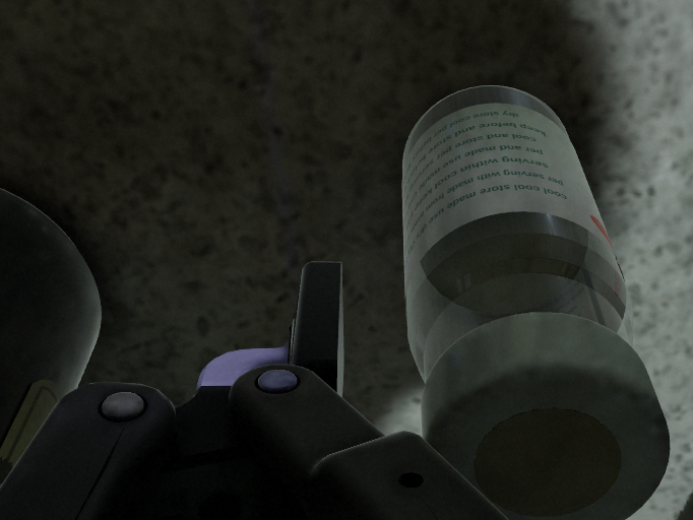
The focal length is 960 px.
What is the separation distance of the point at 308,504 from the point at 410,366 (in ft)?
0.651

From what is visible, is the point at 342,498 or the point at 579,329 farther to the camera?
the point at 579,329

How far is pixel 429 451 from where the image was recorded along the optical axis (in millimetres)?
98

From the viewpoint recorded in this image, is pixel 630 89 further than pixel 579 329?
Yes

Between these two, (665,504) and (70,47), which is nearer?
(70,47)

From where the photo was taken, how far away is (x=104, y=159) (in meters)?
0.264

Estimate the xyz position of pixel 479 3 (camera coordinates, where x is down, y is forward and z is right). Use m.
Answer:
(-0.064, 0.236, 0.033)

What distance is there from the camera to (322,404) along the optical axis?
0.372ft

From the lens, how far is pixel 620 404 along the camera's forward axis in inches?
6.06

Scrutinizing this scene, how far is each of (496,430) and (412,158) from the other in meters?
0.095

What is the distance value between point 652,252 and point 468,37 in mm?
85

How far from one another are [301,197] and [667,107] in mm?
101

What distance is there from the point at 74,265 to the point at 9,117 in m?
0.044

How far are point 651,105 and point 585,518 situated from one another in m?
0.124

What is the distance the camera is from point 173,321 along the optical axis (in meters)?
0.292

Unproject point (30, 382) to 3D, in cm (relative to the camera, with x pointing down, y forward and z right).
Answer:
(2.9, 23.0, -7.5)

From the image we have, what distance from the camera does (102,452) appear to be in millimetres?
105

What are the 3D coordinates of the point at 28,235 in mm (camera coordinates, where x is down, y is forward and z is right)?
(-7, 256, -85)

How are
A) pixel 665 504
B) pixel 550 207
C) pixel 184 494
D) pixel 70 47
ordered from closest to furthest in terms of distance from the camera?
1. pixel 184 494
2. pixel 550 207
3. pixel 70 47
4. pixel 665 504

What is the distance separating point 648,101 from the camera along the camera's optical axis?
248mm

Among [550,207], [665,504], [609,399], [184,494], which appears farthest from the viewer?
[665,504]

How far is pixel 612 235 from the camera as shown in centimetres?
27.1

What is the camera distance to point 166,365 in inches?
11.87
